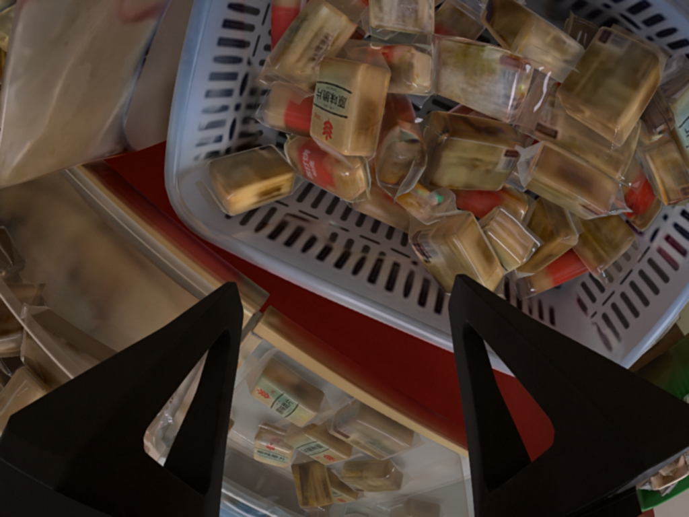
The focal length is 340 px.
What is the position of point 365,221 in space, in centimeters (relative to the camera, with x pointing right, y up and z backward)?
(2.0, 3.4, -31.0)

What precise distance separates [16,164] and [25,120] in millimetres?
37

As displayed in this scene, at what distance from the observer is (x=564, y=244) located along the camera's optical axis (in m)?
0.232

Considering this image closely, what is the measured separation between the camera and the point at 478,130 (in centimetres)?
21.2

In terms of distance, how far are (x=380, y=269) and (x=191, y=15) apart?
0.812 ft

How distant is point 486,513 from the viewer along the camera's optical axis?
63 millimetres

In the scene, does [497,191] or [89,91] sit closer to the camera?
[89,91]

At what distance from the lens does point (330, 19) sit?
0.196 meters

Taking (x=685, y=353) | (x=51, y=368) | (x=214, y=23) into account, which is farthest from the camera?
(x=685, y=353)

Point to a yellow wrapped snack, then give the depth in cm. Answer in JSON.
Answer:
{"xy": [610, 86], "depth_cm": 13.9}

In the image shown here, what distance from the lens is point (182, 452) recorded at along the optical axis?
0.242ft

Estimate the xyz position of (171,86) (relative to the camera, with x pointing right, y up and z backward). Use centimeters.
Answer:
(-16.1, 16.0, -25.6)

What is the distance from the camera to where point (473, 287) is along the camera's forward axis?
0.085 m

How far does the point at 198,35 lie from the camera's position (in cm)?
18.2

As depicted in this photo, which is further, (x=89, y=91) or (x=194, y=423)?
(x=89, y=91)

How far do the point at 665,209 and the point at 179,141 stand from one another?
0.430 m

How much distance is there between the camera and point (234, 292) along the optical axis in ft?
0.320

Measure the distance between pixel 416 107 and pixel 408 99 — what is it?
0.025m
